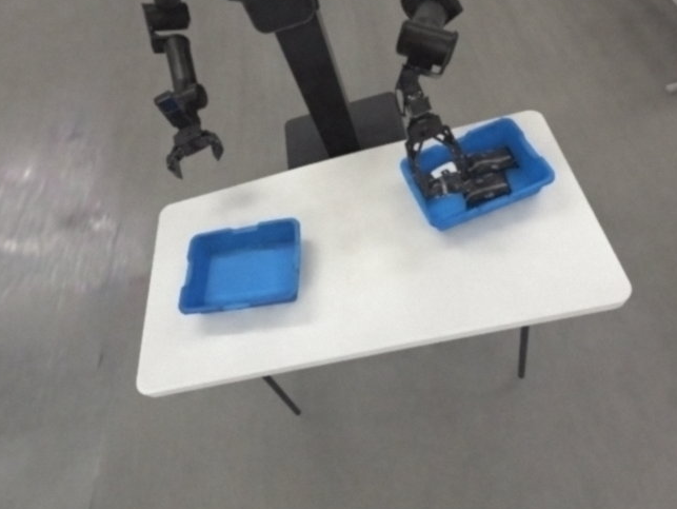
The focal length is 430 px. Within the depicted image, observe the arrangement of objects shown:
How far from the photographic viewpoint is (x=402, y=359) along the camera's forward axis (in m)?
1.727

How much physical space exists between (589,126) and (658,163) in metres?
0.341

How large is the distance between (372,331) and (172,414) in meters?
1.271

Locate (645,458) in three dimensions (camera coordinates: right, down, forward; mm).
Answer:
(984, 654, 1377)

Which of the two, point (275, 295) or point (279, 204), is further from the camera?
point (279, 204)

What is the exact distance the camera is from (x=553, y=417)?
4.913ft

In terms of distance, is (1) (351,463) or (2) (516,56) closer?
(1) (351,463)

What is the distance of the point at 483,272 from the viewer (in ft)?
3.335

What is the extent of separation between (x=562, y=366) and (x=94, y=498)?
1.916 meters

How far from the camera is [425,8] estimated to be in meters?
1.008

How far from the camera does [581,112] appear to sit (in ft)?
6.794

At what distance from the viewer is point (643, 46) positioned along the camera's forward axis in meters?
2.163

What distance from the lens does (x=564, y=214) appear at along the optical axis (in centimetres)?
103.4

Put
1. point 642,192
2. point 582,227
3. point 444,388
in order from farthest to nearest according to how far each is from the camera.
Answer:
point 642,192 > point 444,388 > point 582,227

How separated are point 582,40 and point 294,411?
239.1 cm

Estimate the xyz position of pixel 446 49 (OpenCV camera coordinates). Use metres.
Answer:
(0.234, -0.442, 0.915)

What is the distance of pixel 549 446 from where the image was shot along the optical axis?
4.795 feet

